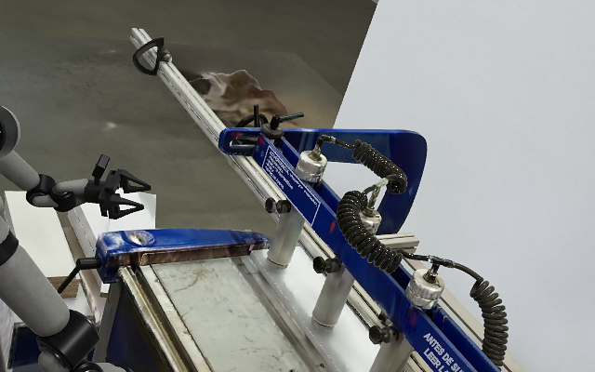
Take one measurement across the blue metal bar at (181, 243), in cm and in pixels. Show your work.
Actual size: about 38.9 cm
Endpoints: (76, 263), (251, 231)
Size in pixels = sqrt((251 - 76)^2 + (263 - 231)^2) = 178 px
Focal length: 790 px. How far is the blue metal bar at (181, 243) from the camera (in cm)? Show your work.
Distance from the camera = focal length * actual size / size in pixels = 790 * 38.9 / 178 = 172.6 cm
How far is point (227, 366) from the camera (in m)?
1.428
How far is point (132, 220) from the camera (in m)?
2.299
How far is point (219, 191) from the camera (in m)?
3.652
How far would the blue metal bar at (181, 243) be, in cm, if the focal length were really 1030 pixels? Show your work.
Distance from the camera = focal length * actual size / size in pixels = 1030 * 38.9 / 178 = 225.1 cm
